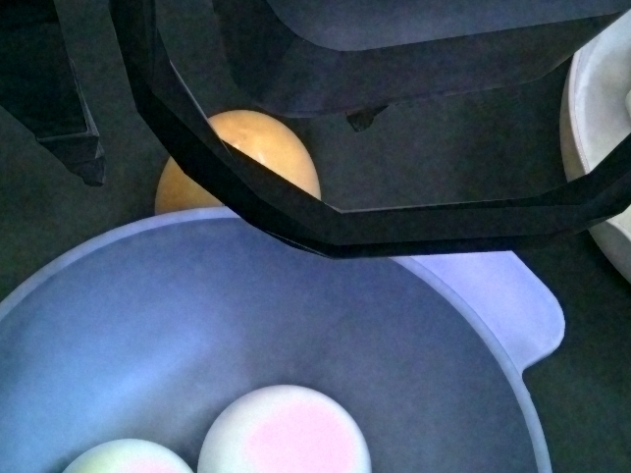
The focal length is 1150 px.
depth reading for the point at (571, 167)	0.286 m
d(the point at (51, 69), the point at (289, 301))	0.078 m
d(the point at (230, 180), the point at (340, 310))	0.148 m
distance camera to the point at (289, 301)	0.264 m
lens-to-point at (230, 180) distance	0.116 m
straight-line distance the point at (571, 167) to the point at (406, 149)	0.048 m
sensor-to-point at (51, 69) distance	0.222 m
